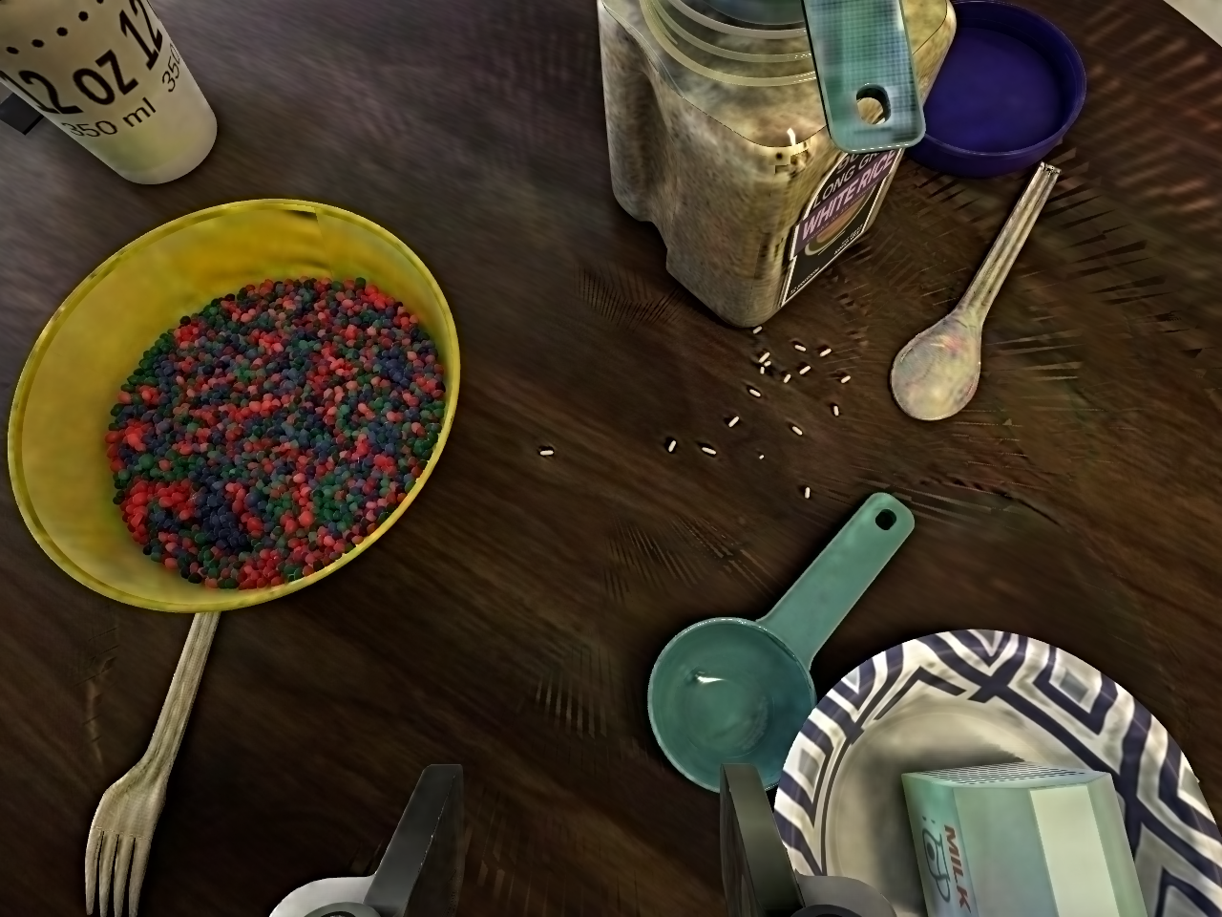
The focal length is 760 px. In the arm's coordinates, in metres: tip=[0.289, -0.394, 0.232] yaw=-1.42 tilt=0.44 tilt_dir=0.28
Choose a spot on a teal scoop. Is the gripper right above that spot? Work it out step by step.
Teal scoop: pixel (748, 708)
Spot straight below the gripper: (629, 752)
Offset right in the picture ≈ 0.048 m
Offset up in the picture ≈ 0.018 m
Picture right, in the arm's axes = (cos(yaw), sin(yaw)) = (cos(-1.42), sin(-1.42)) = (0.150, -0.989)
Picture up, in the arm's axes = (-sin(yaw), cos(yaw)) = (0.989, 0.150)
Move = offset right * picture right + offset up * picture up = 0.048 * (0.150, -0.989) + 0.018 * (0.989, 0.150) = (0.025, -0.045) m
Target = tip + move = (0.289, -0.394) + (0.025, -0.045) = (0.314, -0.439) m
Length of the move = sqrt(0.025^2 + (-0.045)^2) = 0.051 m
Lined up (within 0.02 m)? 0.051 >= 0.02, so no
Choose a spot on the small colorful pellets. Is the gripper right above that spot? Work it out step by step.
Small colorful pellets: pixel (217, 440)
Spot straight below the gripper: (629, 752)
Offset right in the picture ≈ -0.169 m
Offset up in the picture ≈ 0.123 m
Picture right, in the arm's axes = (cos(yaw), sin(yaw)) = (cos(-1.42), sin(-1.42)) = (0.150, -0.989)
Picture up, in the arm's axes = (-sin(yaw), cos(yaw)) = (0.989, 0.150)
Move = offset right * picture right + offset up * picture up = -0.169 * (0.150, -0.989) + 0.123 * (0.989, 0.150) = (0.096, 0.186) m
Target = tip + move = (0.289, -0.394) + (0.096, 0.186) = (0.385, -0.208) m
Length of the move = sqrt(0.096^2 + 0.186^2) = 0.209 m
Lined up (within 0.02 m)? 0.209 >= 0.02, so no
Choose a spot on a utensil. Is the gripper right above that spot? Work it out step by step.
Utensil: pixel (128, 799)
Spot straight below the gripper: (629, 752)
Offset right in the picture ≈ -0.198 m
Offset up in the picture ≈ -0.016 m
Picture right, in the arm's axes = (cos(yaw), sin(yaw)) = (cos(-1.42), sin(-1.42)) = (0.150, -0.989)
Picture up, in the arm's axes = (-sin(yaw), cos(yaw)) = (0.989, 0.150)
Move = offset right * picture right + offset up * picture up = -0.198 * (0.150, -0.989) + (-0.016) * (0.989, 0.150) = (-0.046, 0.193) m
Target = tip + move = (0.289, -0.394) + (-0.046, 0.193) = (0.243, -0.201) m
Length of the move = sqrt((-0.046)^2 + 0.193^2) = 0.198 m
Lined up (within 0.02 m)? 0.198 >= 0.02, so no
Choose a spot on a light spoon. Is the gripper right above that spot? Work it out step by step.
Light spoon: pixel (945, 351)
Spot straight below the gripper: (629, 752)
Offset right in the picture ≈ 0.143 m
Offset up in the picture ≈ 0.169 m
Picture right, in the arm's axes = (cos(yaw), sin(yaw)) = (cos(-1.42), sin(-1.42)) = (0.150, -0.989)
Picture up, in the arm's axes = (-sin(yaw), cos(yaw)) = (0.989, 0.150)
Move = offset right * picture right + offset up * picture up = 0.143 * (0.150, -0.989) + 0.169 * (0.989, 0.150) = (0.189, -0.116) m
Target = tip + move = (0.289, -0.394) + (0.189, -0.116) = (0.478, -0.510) m
Length of the move = sqrt(0.189^2 + (-0.116)^2) = 0.222 m
Lined up (within 0.02 m)? 0.222 >= 0.02, so no
